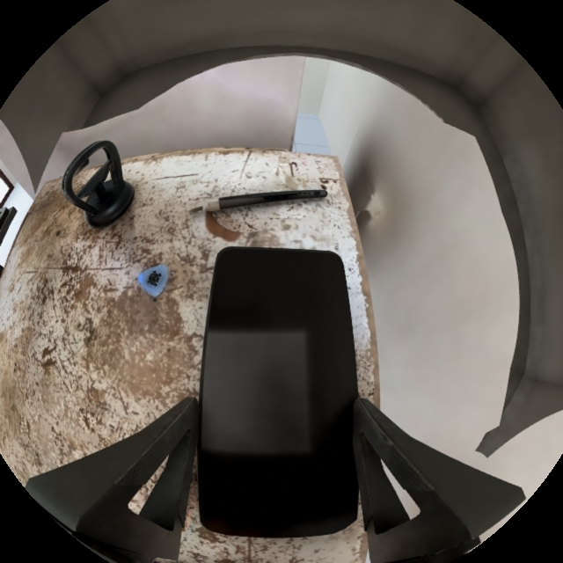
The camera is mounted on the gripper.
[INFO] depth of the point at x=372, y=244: 845mm
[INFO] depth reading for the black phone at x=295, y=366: 97mm
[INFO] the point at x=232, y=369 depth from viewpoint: 95mm
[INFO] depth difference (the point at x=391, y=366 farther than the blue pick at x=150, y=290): 534mm
